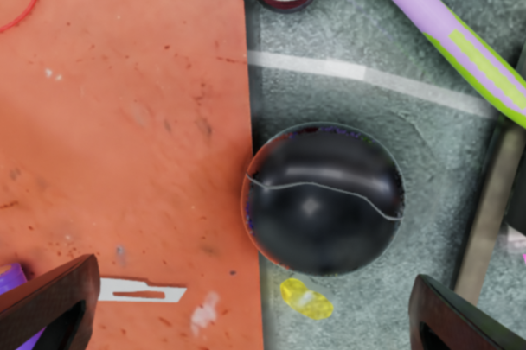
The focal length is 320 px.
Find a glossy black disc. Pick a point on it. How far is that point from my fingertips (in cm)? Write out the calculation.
Where the fingertips would meet: pixel (252, 284), depth ≈ 9.4 cm
Glossy black disc: pixel (327, 178), depth ≈ 11.5 cm
Forward = object depth − fingertip depth = 11.5 − 9.4 = 2.1 cm
Right of the fingertips ≈ 2.6 cm
Down from the fingertips ≈ -2.8 cm
Total distance = √(forward² + right² + down²) = √(2.1² + 2.6² + (-2.8)²) = 4.4 cm
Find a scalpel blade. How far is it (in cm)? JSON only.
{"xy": [133, 284], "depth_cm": 15.0}
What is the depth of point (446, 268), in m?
0.159
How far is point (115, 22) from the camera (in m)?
0.131
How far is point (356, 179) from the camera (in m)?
0.115
